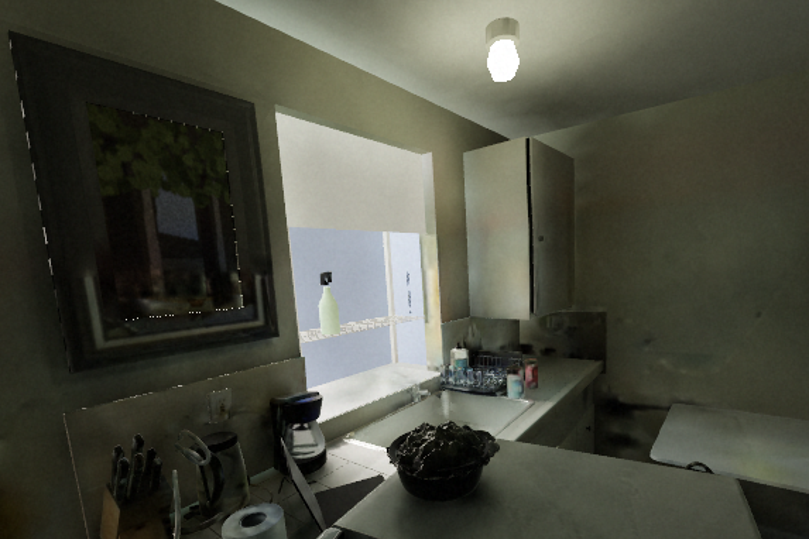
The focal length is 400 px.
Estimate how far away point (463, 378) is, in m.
2.014
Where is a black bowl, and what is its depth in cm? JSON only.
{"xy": [418, 459], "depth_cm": 60.6}
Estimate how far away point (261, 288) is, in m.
1.319
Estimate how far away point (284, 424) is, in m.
1.332
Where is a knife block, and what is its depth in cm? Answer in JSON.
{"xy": [130, 508], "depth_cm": 91.9}
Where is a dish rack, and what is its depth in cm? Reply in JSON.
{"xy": [484, 388], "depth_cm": 200.2}
